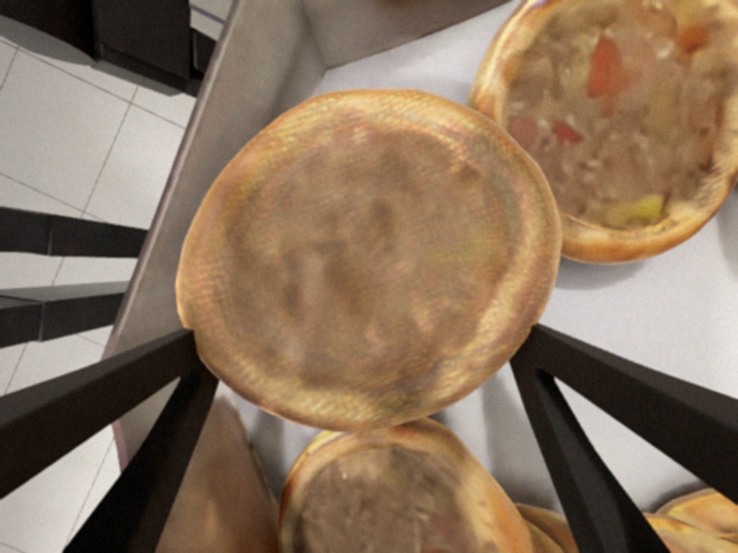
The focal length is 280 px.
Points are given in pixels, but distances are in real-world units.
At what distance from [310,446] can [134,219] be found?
1.490 m

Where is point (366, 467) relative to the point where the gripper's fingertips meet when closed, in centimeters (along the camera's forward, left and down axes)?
(2.2, 0.1, 5.8)

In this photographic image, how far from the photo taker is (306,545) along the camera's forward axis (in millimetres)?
113

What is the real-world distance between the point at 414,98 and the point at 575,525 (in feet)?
0.380

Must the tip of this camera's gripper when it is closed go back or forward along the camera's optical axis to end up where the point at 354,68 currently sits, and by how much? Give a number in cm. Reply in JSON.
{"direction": "forward", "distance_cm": 3.2}

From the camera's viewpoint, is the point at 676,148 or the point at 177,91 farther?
the point at 177,91

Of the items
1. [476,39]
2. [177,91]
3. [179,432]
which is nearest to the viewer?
[179,432]

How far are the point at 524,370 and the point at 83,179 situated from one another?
1731mm

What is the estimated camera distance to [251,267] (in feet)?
0.250

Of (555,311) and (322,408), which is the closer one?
(322,408)

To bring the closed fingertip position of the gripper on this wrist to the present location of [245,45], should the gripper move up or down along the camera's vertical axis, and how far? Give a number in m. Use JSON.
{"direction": "up", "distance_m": 0.086}

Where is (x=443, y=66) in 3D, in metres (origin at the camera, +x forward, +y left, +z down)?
(0.121, -0.033, -0.092)

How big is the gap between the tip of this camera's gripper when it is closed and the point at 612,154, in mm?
109

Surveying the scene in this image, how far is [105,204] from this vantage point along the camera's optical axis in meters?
1.183

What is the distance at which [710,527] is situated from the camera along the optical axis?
0.369 feet

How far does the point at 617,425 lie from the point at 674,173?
0.367 ft

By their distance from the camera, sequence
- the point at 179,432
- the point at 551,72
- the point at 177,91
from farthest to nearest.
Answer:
1. the point at 177,91
2. the point at 551,72
3. the point at 179,432

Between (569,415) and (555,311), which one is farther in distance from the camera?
(555,311)

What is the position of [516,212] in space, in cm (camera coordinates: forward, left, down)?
(7.8, -4.2, -1.8)

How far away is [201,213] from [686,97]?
16.6 cm

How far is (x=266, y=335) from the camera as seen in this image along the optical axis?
3.00 inches

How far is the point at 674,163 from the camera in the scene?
9.9 centimetres

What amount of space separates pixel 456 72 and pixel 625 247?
0.098 metres

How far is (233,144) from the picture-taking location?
0.304 feet

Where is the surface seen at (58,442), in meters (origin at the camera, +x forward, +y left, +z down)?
(0.042, 0.047, 0.025)

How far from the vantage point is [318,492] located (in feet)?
0.373

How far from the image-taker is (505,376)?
12.7cm
